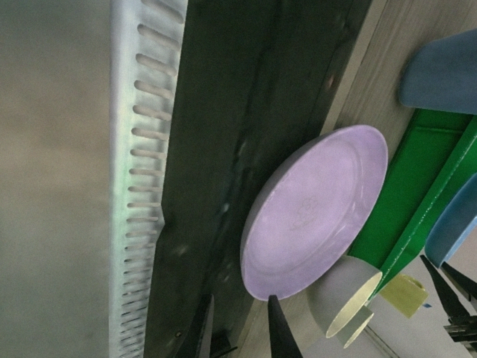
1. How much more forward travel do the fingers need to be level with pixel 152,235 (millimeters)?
16 mm along the approach axis.
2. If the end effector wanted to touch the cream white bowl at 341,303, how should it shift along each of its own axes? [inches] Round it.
The TCP reaches the cream white bowl at 341,303 after a tool-frame translation of 5 in right, 3 in down and 3 in forward.
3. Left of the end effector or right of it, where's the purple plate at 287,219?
Hmm, right.
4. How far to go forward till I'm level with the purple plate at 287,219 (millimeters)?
I'd say 74 mm.
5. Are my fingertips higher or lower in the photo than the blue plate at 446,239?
The fingertips are lower in the photo.
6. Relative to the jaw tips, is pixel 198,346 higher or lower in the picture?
Pixel 198,346 is lower in the picture.
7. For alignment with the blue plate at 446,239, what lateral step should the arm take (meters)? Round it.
0.29 m right, more or less.
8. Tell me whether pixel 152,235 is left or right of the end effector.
Pretty sure it's left.
